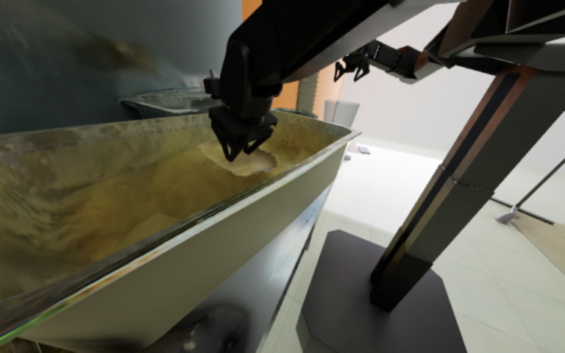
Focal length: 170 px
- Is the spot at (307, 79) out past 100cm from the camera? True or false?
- True.
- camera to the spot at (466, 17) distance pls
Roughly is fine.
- Around 35cm.
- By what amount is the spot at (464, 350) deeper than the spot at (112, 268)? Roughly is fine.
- Around 55cm.
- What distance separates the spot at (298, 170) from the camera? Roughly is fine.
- Around 20cm.
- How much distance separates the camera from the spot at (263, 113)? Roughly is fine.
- Around 25cm.
